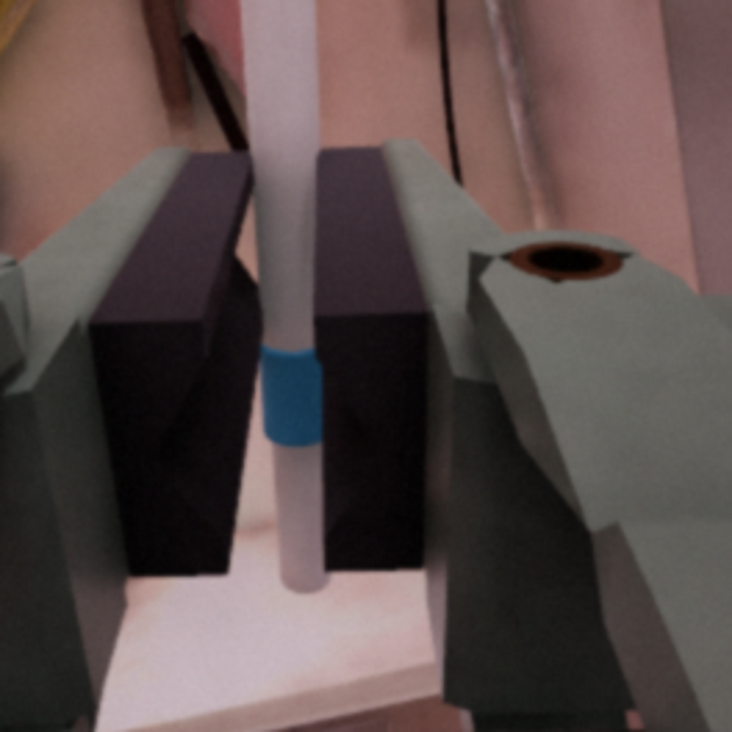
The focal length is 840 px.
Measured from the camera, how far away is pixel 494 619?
5.1 centimetres

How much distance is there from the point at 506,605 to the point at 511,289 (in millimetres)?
19

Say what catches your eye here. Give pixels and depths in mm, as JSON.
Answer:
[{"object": "long thin rod", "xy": [514, 65], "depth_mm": 262}, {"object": "slim brown stick", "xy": [170, 67], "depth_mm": 259}]

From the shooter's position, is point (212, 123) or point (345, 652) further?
point (212, 123)

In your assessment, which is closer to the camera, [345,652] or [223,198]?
[223,198]

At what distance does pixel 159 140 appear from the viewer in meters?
0.270

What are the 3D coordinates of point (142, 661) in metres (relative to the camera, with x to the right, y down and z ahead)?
(-0.071, 0.093, 0.267)

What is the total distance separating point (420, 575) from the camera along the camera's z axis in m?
0.273

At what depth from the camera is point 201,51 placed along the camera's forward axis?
25.6 centimetres

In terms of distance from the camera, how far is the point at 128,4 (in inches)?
10.03

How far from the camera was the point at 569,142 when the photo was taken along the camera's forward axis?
24.5cm

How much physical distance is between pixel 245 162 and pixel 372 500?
0.047 m

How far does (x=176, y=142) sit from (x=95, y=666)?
0.237m

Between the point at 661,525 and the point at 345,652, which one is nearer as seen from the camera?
the point at 661,525

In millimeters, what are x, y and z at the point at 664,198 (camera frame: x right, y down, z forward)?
(63, -36, 183)

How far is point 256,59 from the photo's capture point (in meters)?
0.090

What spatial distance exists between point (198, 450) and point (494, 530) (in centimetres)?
2.8

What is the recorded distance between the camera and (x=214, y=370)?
0.078m
